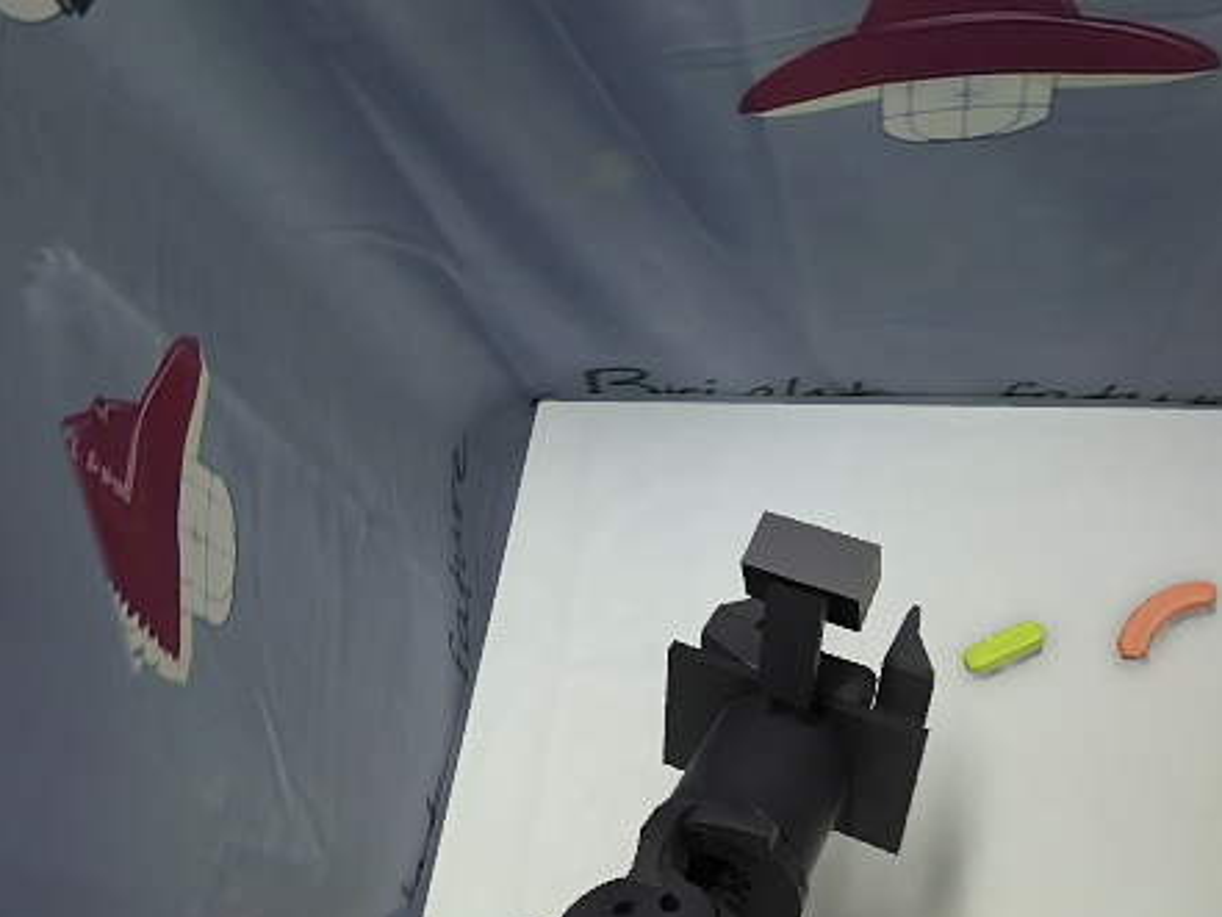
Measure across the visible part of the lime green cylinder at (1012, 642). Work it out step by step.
Actual size ≈ 5.6 cm
Opposite edges: (964, 665), (1043, 628)
Size in the image = √((1043 − 964)² + (665 − 628)²) = 87 px
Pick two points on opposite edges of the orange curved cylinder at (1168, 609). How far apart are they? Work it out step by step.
Actual size ≈ 7.2 cm
Opposite edges: (1116, 649), (1207, 581)
Size in the image = √((1207 − 1116)² + (649 − 581)²) = 114 px
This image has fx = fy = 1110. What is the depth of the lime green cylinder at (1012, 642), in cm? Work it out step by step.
Depth = focal length × actual size / size in the image = 1110 × 5.6 / 87 = 71.4 cm
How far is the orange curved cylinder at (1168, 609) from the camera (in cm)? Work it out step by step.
Depth = focal length × actual size / size in the image = 1110 × 7.2 / 114 = 70.1 cm
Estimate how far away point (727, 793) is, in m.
0.379
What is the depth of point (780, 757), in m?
0.394
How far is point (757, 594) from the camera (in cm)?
39.0
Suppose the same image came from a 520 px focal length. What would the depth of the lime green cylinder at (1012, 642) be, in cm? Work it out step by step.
Depth = focal length × actual size / size in the image = 520 × 5.6 / 87 = 33.5 cm
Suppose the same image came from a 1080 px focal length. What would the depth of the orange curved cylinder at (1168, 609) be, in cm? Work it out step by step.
Depth = focal length × actual size / size in the image = 1080 × 7.2 / 114 = 68.2 cm
